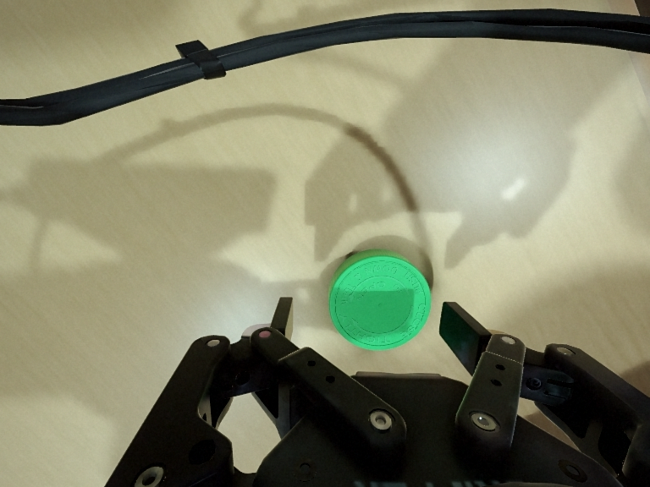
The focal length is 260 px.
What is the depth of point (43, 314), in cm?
20.4
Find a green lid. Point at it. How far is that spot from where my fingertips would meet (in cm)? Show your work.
Where the fingertips would meet: pixel (363, 305), depth ~ 16.7 cm
Green lid: pixel (394, 300), depth ~ 17.9 cm
Forward = object depth - fingertip depth = 17.9 - 16.7 = 1.2 cm
Right of the fingertips ~ 2.3 cm
Down from the fingertips ~ 0.0 cm
Distance = sqrt(forward**2 + right**2 + down**2) = sqrt(1.2**2 + 2.3**2 + 0.0**2) = 2.6 cm
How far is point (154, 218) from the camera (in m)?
0.188
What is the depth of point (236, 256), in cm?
19.3
